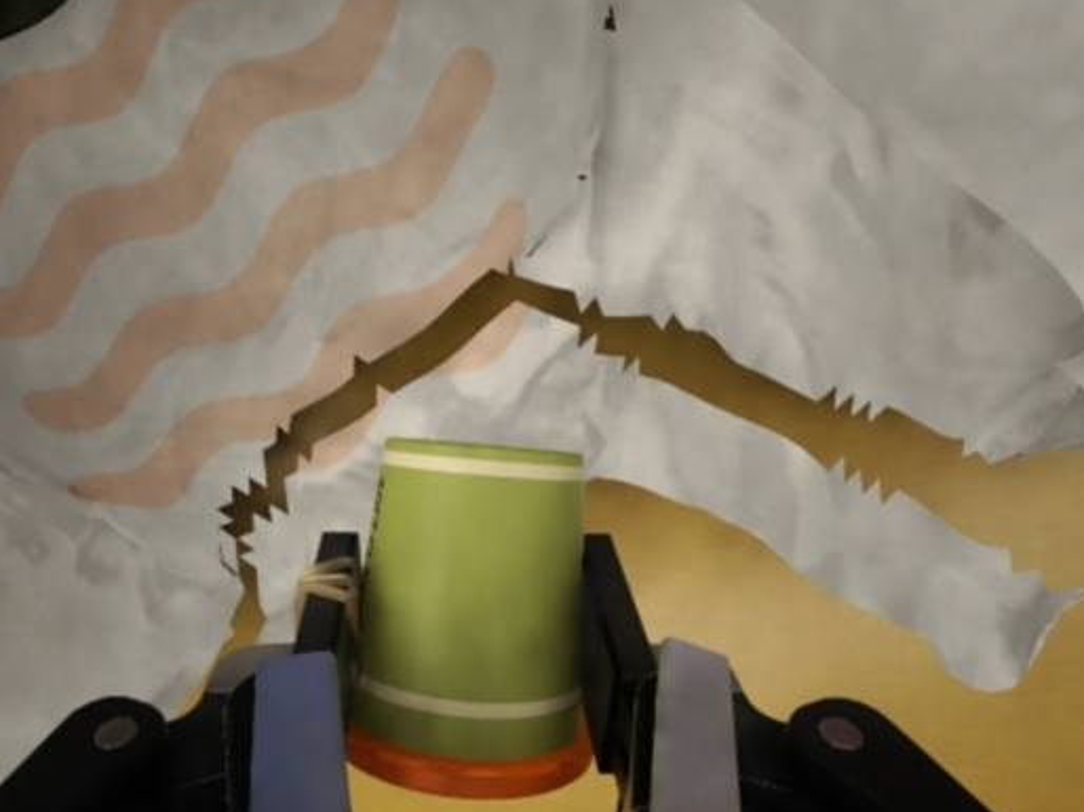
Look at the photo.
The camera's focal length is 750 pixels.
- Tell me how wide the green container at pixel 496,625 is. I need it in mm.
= 37
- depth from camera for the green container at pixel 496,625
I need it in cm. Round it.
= 12
